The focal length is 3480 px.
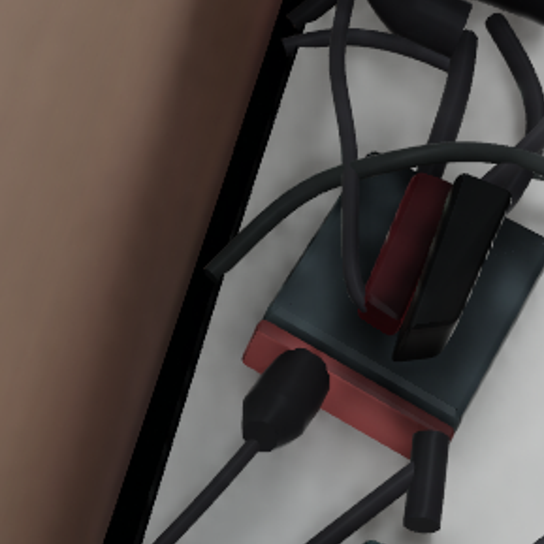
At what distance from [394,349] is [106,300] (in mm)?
77

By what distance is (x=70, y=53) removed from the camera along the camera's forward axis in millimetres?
972

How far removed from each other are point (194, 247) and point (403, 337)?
64 mm

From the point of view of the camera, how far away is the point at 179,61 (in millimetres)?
976

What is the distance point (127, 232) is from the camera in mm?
937

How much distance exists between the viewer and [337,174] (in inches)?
37.48

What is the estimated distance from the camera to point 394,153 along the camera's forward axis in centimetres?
95.0

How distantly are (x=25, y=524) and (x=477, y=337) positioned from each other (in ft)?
0.45

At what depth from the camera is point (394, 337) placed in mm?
928

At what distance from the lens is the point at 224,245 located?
977mm

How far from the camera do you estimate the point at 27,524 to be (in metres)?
0.88

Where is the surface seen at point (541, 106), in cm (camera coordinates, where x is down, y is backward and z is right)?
(-4.7, -98.9, 7.7)

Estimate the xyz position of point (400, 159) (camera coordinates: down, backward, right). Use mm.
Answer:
(-31, -949, 35)

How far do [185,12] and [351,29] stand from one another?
0.05 m

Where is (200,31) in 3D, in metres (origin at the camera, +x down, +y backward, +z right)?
(-0.068, -0.983, -0.020)

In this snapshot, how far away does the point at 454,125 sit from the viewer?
97.8 centimetres
